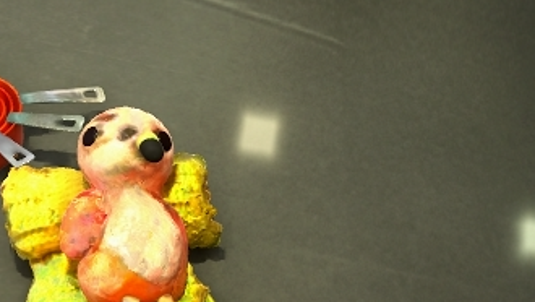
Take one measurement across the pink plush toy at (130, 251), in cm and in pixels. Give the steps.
Physical span ~ 8.8 cm
Opposite edges: (79, 260), (187, 243)
Apparent span = sqrt((187 - 79)**2 + (260 - 243)**2) = 109 px
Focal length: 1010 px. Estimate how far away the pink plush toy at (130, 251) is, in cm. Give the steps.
Depth = focal length * physical span / apparent span = 1010 * 8.8 / 109 = 81.5 cm
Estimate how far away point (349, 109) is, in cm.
101.8
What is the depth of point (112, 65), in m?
1.036
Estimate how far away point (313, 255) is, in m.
0.903
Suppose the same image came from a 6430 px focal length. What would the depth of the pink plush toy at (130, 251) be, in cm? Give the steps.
Depth = focal length * physical span / apparent span = 6430 * 8.8 / 109 = 519.1 cm
